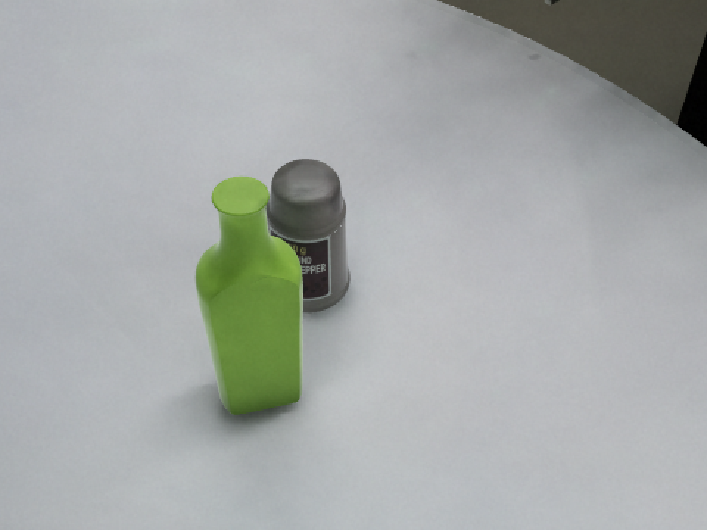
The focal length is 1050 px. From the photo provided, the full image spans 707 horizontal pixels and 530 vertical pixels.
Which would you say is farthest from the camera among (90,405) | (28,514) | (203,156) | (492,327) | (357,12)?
(357,12)

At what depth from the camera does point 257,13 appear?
68.4cm

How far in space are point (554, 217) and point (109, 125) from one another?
0.257 meters

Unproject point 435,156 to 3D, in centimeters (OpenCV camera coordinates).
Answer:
(4.7, -6.2, 59.6)

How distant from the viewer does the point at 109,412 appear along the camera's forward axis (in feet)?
1.548

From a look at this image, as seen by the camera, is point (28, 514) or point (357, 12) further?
point (357, 12)

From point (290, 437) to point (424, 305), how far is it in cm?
10.1

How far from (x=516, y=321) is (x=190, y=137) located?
0.217m

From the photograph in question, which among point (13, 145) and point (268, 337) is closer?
point (268, 337)

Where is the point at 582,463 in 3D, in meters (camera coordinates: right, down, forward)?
(0.101, 0.088, 0.461)

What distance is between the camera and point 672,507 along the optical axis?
17.63 inches

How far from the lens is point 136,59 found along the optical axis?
646 mm

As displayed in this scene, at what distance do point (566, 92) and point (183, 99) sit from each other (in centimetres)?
23.2

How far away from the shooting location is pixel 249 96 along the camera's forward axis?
626 millimetres

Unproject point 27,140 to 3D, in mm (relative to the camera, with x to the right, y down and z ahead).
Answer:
(-183, -70, 593)

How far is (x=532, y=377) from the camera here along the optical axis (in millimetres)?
492

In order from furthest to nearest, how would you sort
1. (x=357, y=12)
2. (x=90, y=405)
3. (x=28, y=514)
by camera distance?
(x=357, y=12)
(x=90, y=405)
(x=28, y=514)

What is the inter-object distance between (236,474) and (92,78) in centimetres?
29.0

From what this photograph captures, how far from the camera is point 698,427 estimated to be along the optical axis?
1.561 ft

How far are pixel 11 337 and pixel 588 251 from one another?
11.51 inches

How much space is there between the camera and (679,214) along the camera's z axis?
0.571 metres

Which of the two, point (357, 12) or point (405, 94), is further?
point (357, 12)

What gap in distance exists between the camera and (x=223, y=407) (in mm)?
476
